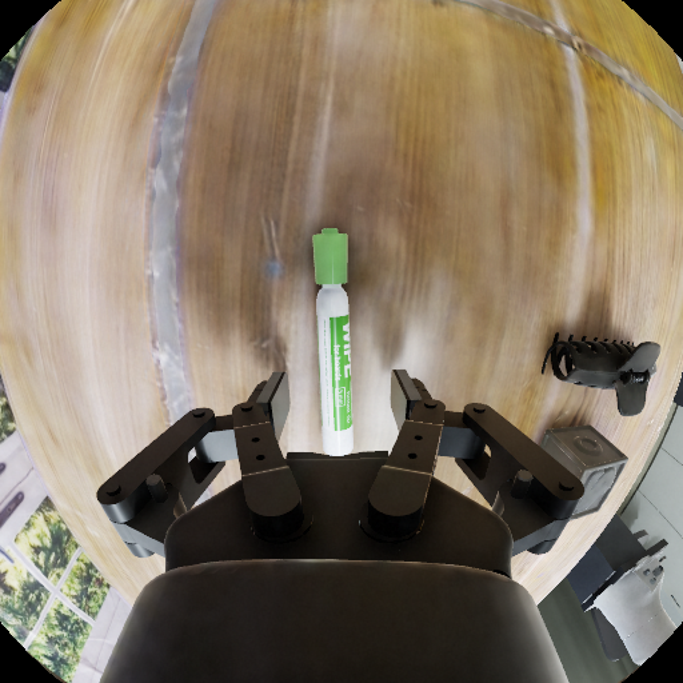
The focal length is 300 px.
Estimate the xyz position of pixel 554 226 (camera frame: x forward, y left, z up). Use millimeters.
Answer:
(146, -131, 71)

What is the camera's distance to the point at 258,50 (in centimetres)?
11.6

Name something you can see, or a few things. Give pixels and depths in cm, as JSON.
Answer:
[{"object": "green cylinder", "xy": [328, 263], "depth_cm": 13.8}]

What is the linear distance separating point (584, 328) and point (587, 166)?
4.47 inches

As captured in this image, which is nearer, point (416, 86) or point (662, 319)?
point (416, 86)

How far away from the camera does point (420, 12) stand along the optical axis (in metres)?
0.105

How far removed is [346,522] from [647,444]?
1.238 feet

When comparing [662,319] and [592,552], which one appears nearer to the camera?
[662,319]

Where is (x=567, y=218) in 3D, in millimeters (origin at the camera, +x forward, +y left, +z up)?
(144, -143, 78)

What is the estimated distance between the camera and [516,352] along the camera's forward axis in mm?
169

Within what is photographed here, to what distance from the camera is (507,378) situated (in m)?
0.174

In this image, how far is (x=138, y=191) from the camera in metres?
0.140

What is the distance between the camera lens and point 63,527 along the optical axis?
0.785 ft

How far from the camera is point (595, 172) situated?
133 mm

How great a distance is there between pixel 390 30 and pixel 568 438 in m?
0.300

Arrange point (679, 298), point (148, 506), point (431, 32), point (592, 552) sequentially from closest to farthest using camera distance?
point (148, 506) → point (431, 32) → point (679, 298) → point (592, 552)

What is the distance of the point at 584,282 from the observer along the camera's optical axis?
0.155 metres

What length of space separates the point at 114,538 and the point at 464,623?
41.3 centimetres
